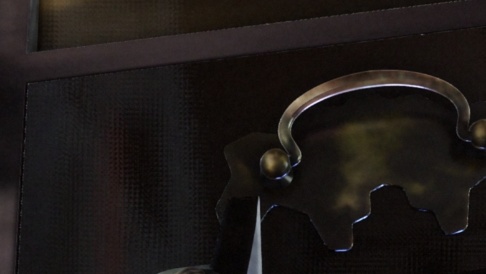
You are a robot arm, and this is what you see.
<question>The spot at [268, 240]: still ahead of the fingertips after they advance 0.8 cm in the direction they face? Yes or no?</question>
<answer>Yes.</answer>
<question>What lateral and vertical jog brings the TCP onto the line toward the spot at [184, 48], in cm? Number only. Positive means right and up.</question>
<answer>-7, 2</answer>
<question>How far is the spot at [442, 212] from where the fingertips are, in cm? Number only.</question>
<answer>3</answer>
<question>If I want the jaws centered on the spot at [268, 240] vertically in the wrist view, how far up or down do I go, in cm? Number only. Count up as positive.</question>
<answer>-2</answer>
